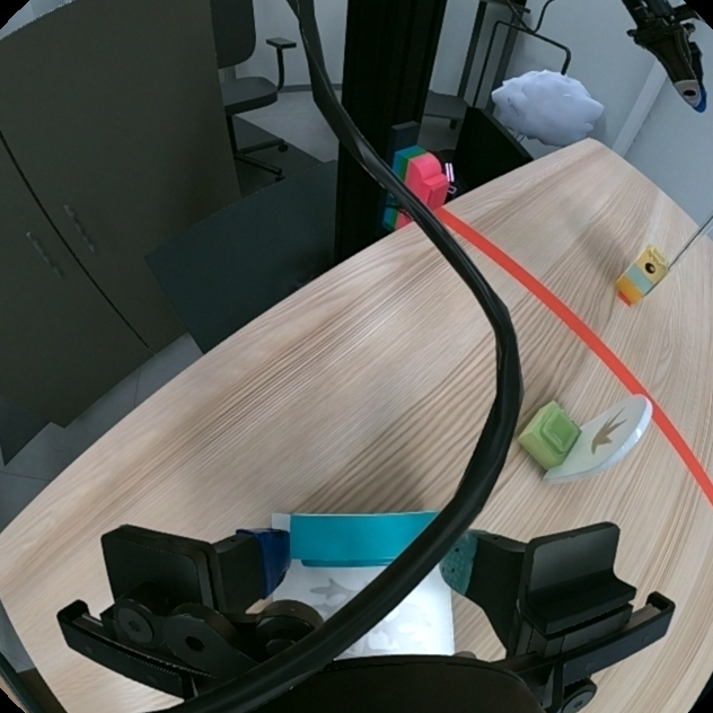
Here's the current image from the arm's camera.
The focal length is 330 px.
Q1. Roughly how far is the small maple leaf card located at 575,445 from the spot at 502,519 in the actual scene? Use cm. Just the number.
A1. 6.9

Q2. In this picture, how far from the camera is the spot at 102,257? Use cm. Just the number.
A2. 60.8

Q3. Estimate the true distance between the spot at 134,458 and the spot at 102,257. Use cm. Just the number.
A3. 69.4

